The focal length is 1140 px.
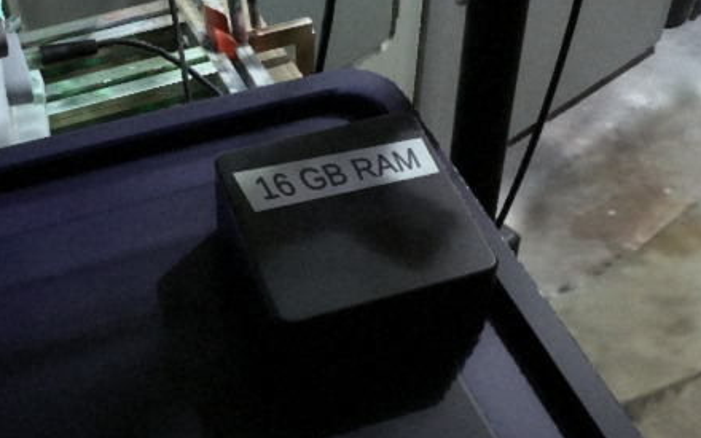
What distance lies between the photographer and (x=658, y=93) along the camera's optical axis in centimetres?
218.2

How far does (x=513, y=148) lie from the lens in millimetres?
2062

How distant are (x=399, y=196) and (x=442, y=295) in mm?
59

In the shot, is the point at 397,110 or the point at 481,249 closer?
the point at 481,249

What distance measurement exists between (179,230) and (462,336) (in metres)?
0.164

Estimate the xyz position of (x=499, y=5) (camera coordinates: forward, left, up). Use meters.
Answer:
(0.659, -0.084, 0.121)

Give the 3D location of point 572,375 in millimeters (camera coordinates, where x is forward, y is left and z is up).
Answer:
(546, -105, -74)

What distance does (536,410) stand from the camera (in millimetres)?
548

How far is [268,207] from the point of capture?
0.556 m

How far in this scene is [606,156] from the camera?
2.054m

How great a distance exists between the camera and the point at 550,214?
76.79 inches

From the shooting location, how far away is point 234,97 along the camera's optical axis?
674mm

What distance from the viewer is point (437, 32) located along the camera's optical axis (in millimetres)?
1685

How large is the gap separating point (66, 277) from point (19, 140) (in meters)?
0.258

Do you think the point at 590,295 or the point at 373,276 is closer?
the point at 373,276

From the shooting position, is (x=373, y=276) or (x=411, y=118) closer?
(x=373, y=276)

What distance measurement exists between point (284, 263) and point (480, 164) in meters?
0.247

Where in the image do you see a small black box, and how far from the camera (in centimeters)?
(301, 249), 54.0 centimeters
